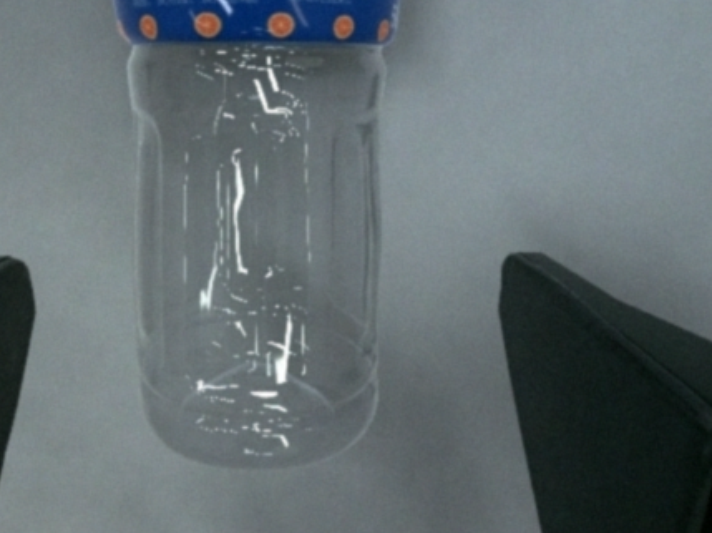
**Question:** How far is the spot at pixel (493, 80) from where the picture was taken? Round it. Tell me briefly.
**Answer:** Approximately 19 cm.

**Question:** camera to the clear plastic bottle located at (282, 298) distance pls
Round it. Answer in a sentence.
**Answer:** I'd estimate 14 cm.

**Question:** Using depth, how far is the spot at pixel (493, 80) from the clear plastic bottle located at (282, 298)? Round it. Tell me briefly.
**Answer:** Approximately 10 cm.

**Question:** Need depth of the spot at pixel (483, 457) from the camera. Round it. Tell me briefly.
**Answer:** Approximately 24 cm.

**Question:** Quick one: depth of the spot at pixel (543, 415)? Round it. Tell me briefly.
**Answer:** Estimated at 11 cm.

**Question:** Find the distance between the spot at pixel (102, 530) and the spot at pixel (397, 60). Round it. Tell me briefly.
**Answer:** Approximately 19 cm.

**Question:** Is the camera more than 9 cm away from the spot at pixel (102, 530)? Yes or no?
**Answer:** Yes

